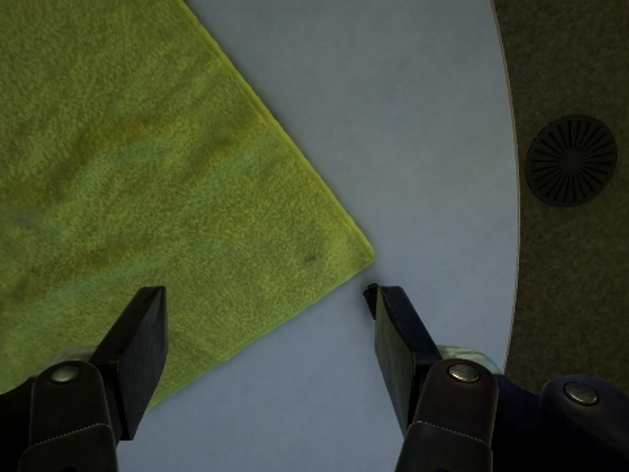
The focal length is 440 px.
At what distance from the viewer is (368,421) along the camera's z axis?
397mm

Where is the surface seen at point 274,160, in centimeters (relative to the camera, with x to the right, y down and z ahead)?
(-3.0, -5.7, 33.0)

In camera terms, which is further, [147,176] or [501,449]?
[147,176]

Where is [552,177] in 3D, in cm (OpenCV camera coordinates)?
(57.7, -14.2, 110.7)

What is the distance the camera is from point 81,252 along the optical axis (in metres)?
0.334

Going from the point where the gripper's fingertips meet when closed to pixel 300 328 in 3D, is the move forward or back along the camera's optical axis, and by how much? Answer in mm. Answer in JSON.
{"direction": "forward", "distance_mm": 237}

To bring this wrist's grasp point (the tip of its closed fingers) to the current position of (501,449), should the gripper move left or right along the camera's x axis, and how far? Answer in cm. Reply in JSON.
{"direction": "right", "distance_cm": 4.6}

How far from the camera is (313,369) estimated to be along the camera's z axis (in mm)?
380

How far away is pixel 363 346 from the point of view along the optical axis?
0.379 m

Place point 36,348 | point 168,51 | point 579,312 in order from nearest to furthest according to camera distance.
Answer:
point 168,51 < point 36,348 < point 579,312

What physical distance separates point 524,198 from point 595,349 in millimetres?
481

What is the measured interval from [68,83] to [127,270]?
0.143 meters

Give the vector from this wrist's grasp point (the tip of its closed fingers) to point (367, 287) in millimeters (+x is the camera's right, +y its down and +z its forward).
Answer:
(55, 20, 222)

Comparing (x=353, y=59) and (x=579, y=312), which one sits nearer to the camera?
(x=353, y=59)

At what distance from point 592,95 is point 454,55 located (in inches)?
37.03

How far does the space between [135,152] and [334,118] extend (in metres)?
0.150

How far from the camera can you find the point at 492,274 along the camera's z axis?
372 millimetres

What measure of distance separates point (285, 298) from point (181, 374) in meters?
0.111

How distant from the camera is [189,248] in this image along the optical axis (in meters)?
0.341

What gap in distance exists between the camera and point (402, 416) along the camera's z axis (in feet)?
0.325

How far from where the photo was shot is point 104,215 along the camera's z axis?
0.330 metres

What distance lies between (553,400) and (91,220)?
332 millimetres

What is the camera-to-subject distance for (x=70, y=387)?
3.03 inches

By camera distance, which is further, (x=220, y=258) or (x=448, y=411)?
(x=220, y=258)

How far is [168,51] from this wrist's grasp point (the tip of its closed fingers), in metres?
0.245

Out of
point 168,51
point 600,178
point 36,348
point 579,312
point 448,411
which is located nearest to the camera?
point 448,411

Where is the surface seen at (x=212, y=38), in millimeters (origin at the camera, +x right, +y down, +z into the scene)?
(-73, -141, 310)
